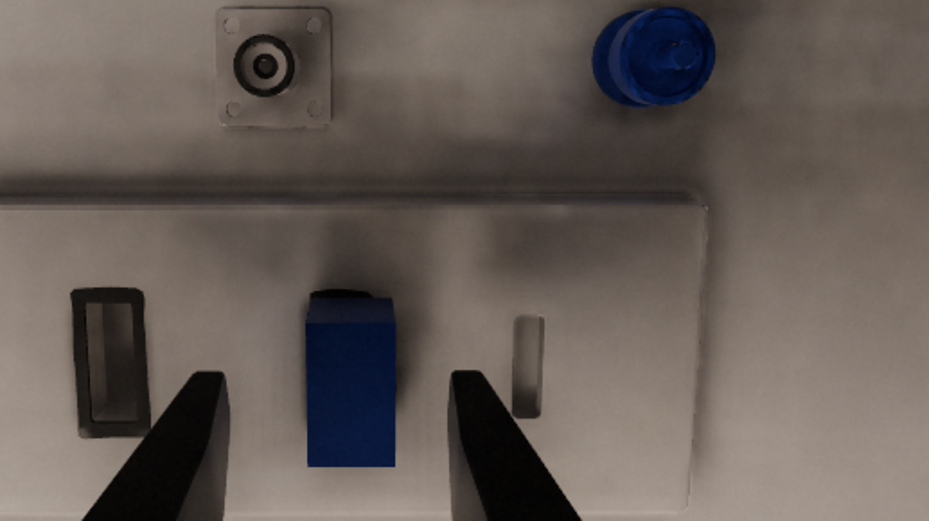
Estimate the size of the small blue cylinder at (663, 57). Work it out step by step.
Actual span ≈ 1.8 cm
Opposite edges: (593, 57), (715, 57)
Span in pixels = 715 - 593 = 122 px
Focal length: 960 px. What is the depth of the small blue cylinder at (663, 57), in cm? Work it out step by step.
Depth = focal length × actual span / span in pixels = 960 × 1.8 / 122 = 14.2 cm
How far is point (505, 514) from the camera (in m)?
0.105
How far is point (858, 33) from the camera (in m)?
0.147
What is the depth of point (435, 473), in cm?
15.3
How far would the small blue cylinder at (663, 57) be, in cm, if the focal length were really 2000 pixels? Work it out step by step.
Depth = focal length × actual span / span in pixels = 2000 × 1.8 / 122 = 29.5 cm
